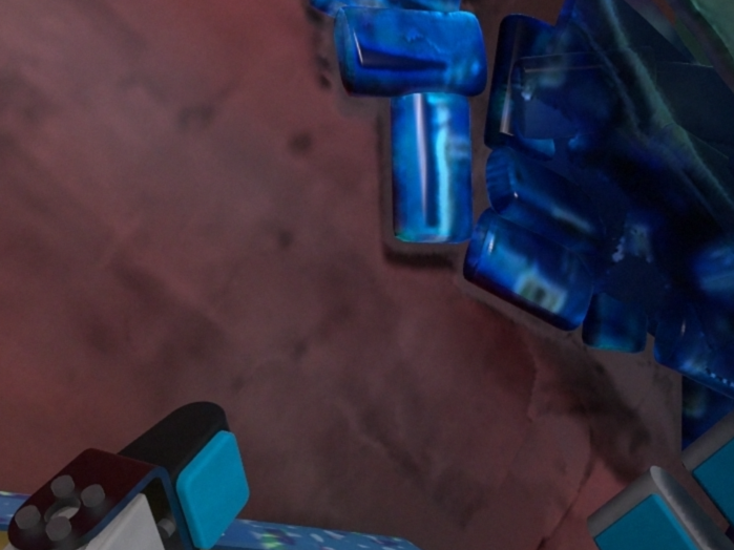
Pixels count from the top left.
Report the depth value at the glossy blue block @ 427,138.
approximately 25 cm
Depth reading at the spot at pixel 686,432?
approximately 32 cm
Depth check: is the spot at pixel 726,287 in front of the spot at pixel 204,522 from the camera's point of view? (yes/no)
no
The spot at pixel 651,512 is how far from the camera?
approximately 16 cm
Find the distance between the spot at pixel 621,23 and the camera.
approximately 27 cm
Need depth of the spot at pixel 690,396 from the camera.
approximately 32 cm
